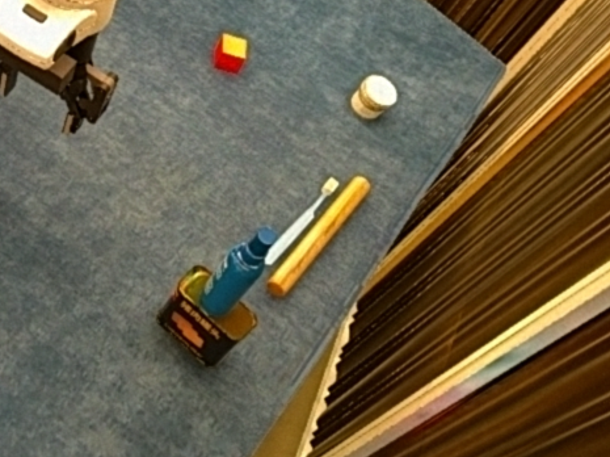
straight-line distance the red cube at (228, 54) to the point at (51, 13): 0.52 meters.
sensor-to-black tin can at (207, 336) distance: 1.04 meters.
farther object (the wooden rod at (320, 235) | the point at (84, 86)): The wooden rod at (320, 235).
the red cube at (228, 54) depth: 1.30 meters.
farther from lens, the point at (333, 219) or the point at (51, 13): The point at (333, 219).
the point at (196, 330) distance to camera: 1.05 meters.
